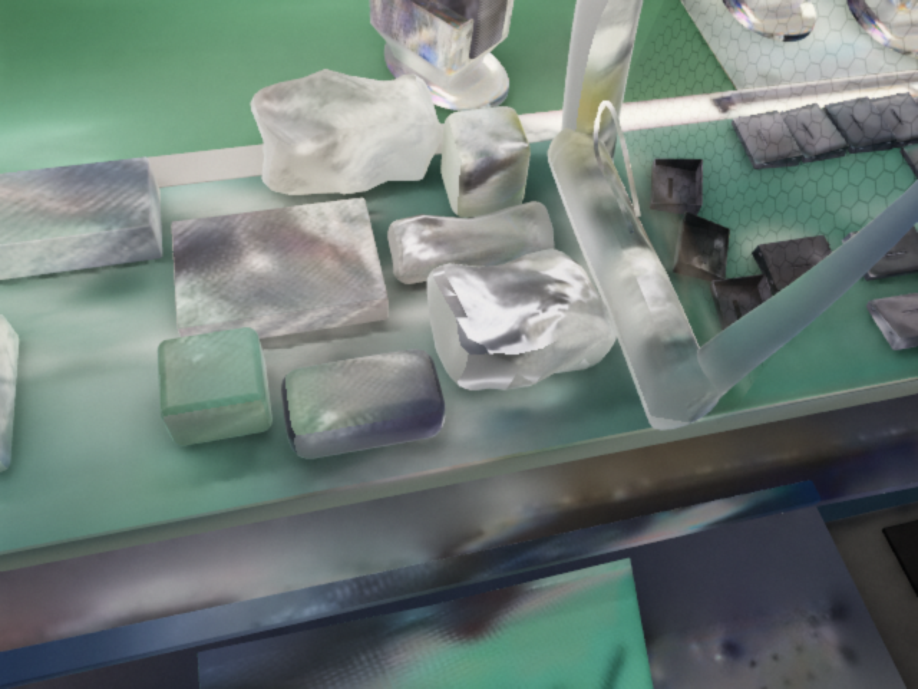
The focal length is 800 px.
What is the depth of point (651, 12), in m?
1.081
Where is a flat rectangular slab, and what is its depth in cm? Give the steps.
Pixel: (324, 282)
Edge pixels: (175, 285), (378, 259)
Size in the image = sqrt((378 - 175)**2 + (285 - 259)**2) = 205 px
Real size ~ 18.9 cm
Distance = focal length * real size / size in the image = 800 * 18.9 / 205 = 73.8 cm
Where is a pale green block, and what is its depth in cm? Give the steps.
Pixel: (205, 405)
Edge pixels: (159, 394), (266, 378)
Size in the image = sqrt((266 - 159)**2 + (394 - 378)**2) = 108 px
Real size ~ 8.6 cm
Distance = focal length * real size / size in the image = 800 * 8.6 / 108 = 63.7 cm
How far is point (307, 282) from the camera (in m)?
0.750
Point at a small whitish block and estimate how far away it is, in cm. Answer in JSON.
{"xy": [471, 164], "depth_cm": 78.1}
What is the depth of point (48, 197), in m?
0.768
